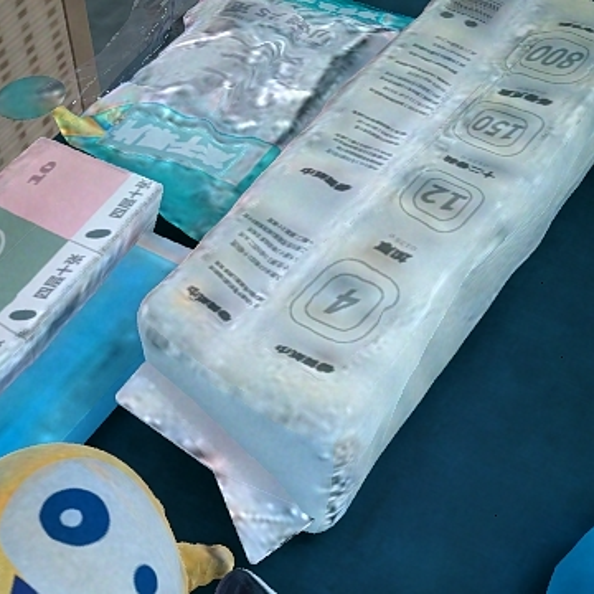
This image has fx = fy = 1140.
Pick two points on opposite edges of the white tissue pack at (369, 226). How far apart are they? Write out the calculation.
Actual size ≈ 12.6 cm
Opposite edges: (276, 158), (485, 311)
Size in pixels = √((485 − 276)² + (311 − 158)²) = 259 px
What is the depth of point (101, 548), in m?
0.393
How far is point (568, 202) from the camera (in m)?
0.611
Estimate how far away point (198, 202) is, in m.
0.595
